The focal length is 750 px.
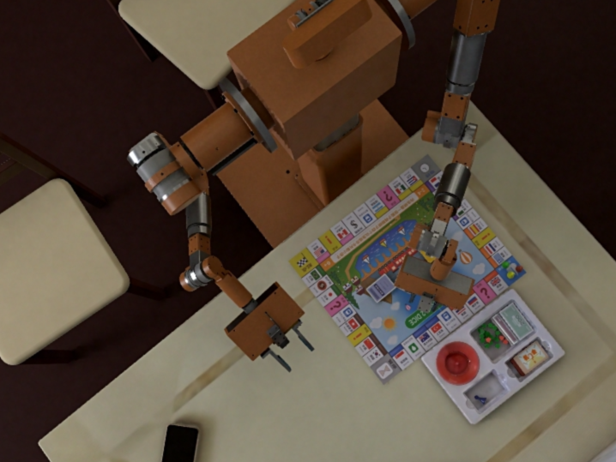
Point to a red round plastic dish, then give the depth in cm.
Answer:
(462, 367), 176.4 cm

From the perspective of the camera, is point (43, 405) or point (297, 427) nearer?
point (297, 427)

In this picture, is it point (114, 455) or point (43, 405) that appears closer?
point (114, 455)

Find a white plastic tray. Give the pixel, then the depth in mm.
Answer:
[498,387], 1764 mm

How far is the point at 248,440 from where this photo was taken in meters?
1.78

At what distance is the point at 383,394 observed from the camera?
1780 millimetres

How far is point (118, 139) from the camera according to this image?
2.72 meters

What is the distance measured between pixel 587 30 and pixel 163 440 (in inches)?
79.77

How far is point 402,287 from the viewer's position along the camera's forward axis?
166.9 centimetres

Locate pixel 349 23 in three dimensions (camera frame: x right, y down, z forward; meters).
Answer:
(0.066, -0.327, 1.179)

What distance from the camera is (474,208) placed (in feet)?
6.04

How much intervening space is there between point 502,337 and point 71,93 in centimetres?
182.3

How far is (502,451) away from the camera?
1742mm

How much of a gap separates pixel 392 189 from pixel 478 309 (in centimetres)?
36.0

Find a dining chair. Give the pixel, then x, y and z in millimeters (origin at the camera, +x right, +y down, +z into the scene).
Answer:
(51, 249), at (-748, 53, 2193)

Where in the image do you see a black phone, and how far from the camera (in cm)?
(175, 446), 178.0 cm

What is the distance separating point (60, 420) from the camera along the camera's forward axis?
8.421ft

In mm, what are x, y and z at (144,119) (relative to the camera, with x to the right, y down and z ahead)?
(-595, -406, 2729)

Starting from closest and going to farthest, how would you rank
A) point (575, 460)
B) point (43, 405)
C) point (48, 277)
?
point (575, 460)
point (48, 277)
point (43, 405)

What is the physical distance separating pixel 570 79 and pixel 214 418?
174.9cm

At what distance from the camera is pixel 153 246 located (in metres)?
2.65
